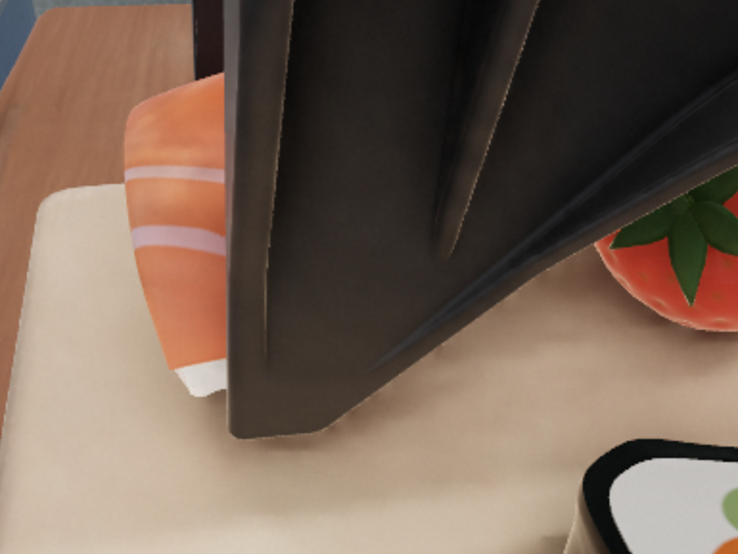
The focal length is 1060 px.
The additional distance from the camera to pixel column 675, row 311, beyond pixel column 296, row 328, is 28 mm.
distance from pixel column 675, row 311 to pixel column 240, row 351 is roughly 66 mm
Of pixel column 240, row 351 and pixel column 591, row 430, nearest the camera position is pixel column 240, row 351.
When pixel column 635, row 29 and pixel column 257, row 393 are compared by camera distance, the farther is pixel column 257, row 393.
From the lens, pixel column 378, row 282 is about 122 mm away.
